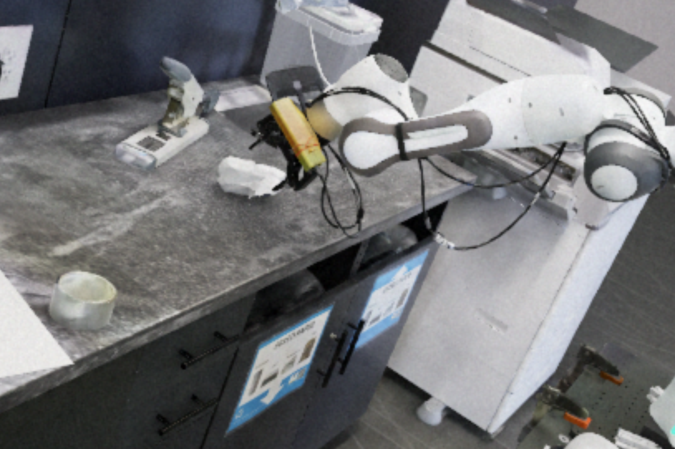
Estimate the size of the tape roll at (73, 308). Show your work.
True size: about 8.5 cm
Opposite edges: (53, 294), (112, 308)
Size in the image = sqrt((112 - 53)^2 + (308 - 294)^2) = 61 px
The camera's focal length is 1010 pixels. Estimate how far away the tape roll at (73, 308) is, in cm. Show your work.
Depth = focal length * true size / size in the image = 1010 * 8.5 / 61 = 140.7 cm
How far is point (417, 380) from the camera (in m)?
3.111
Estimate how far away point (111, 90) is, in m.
2.189
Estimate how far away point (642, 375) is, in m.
1.978
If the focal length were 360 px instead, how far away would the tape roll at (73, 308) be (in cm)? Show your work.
Depth = focal length * true size / size in the image = 360 * 8.5 / 61 = 50.2 cm
